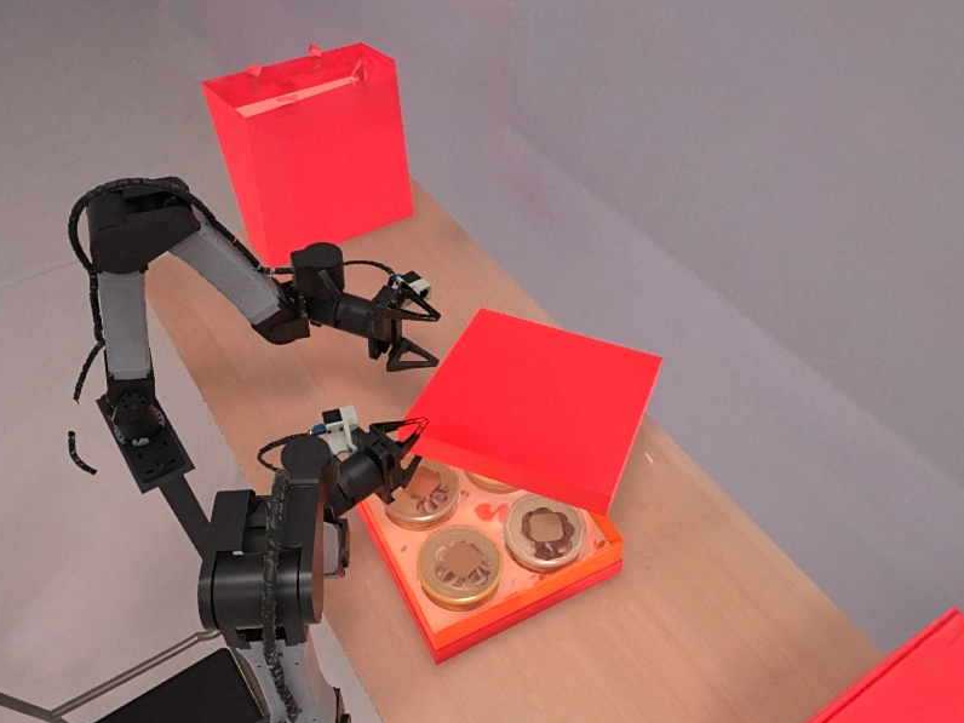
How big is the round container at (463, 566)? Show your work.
Physical span ≈ 11.1 cm
Edge pixels: (416, 565), (502, 565)
Span in pixels = 502 - 416 = 86 px
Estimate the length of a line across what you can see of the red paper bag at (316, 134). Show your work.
Physical span ≈ 32.9 cm
Edge pixels: (294, 59), (349, 239)
Span in pixels = √((349 - 294)² + (239 - 59)²) = 188 px
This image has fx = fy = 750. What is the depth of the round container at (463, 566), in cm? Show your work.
Distance from the camera = focal length × physical span / span in pixels = 750 × 11.1 / 86 = 96.8 cm
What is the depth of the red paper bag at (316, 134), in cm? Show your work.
Distance from the camera = focal length × physical span / span in pixels = 750 × 32.9 / 188 = 131.2 cm
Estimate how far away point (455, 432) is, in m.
0.986
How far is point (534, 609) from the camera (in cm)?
100.0
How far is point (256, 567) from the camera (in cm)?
61.0
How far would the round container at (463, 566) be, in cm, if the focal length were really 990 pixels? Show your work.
Distance from the camera = focal length × physical span / span in pixels = 990 × 11.1 / 86 = 127.8 cm
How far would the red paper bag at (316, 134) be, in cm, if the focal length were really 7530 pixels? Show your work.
Distance from the camera = focal length × physical span / span in pixels = 7530 × 32.9 / 188 = 1317.8 cm
